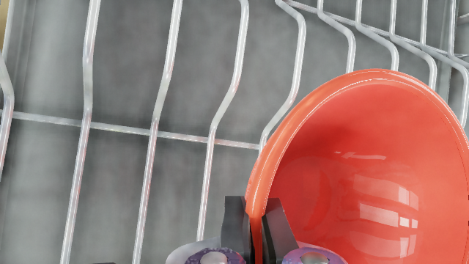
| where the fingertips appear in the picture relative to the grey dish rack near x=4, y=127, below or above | below |
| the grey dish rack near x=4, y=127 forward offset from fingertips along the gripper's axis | 1.1 inches |
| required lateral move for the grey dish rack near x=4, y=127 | left |
